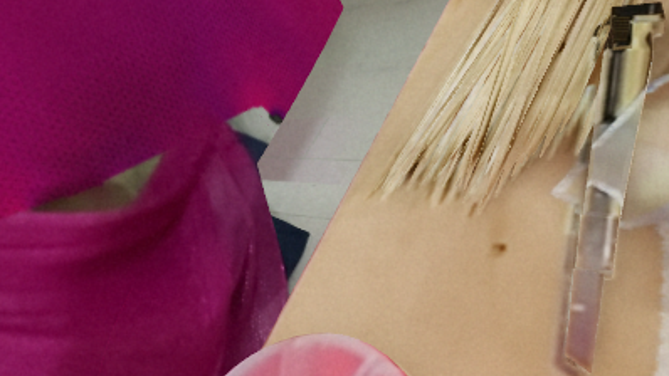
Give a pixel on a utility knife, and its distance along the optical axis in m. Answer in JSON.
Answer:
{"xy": [629, 79], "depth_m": 0.224}

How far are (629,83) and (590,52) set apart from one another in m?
0.043

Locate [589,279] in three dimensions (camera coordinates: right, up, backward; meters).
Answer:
(0.097, -0.034, -0.180)

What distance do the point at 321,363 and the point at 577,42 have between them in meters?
0.212

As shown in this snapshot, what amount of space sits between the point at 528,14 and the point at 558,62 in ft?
0.207

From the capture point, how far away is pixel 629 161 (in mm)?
200

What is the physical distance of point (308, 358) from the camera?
19.6cm

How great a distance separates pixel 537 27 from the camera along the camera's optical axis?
29.3 cm

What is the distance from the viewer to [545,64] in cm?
26.2

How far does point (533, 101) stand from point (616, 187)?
0.240 feet

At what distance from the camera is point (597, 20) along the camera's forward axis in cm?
27.1

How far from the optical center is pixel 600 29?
10.43 inches

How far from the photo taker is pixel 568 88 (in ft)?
0.814

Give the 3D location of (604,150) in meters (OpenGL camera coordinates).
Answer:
(0.119, 0.017, -0.207)

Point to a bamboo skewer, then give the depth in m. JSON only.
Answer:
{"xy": [510, 165], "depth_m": 0.232}

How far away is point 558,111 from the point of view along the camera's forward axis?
241 mm
